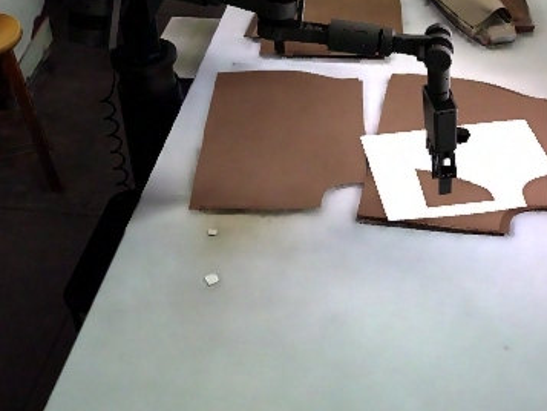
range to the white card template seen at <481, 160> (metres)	2.09
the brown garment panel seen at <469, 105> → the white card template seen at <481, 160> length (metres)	0.22
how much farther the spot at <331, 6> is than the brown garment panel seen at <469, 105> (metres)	0.40
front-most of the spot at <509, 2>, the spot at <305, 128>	spot at <305, 128>
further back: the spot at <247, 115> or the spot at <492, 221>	spot at <247, 115>
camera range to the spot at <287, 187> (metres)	2.06
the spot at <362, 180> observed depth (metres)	2.07
